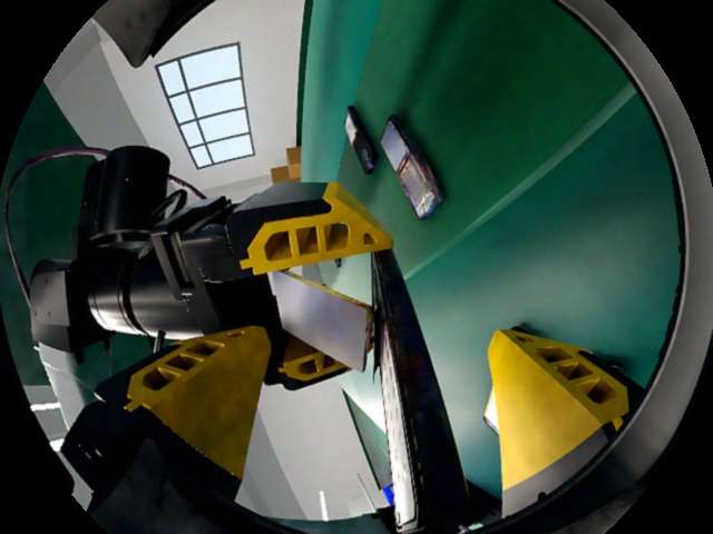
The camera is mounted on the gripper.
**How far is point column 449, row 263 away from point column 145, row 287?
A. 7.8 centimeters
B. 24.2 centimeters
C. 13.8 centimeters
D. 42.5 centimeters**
B

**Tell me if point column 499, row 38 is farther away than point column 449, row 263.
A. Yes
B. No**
B

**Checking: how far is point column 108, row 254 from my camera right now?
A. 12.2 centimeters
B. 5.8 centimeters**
A

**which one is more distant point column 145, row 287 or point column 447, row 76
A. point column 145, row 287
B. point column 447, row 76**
B

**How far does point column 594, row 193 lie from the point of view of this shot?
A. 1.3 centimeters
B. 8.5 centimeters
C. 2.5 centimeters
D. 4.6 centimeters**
B

